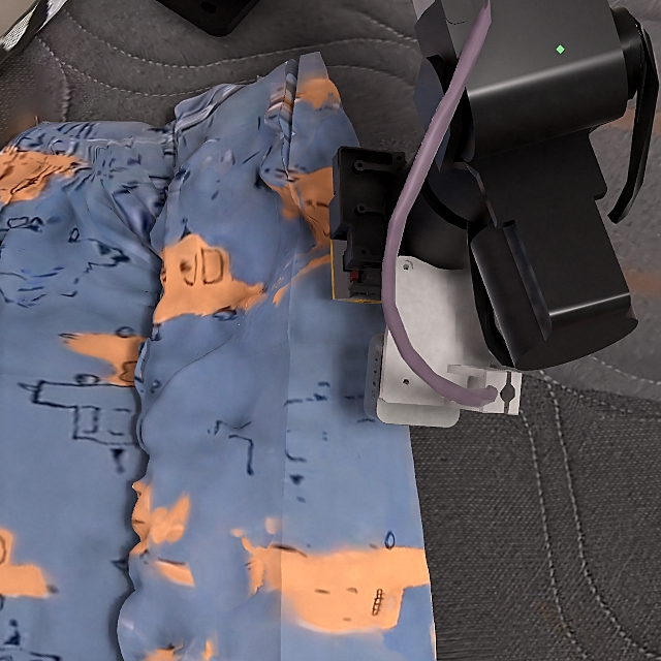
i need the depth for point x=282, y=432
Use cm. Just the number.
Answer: 103.1
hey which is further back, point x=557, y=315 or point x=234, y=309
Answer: point x=234, y=309
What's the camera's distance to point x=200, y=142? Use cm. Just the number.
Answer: 113.4
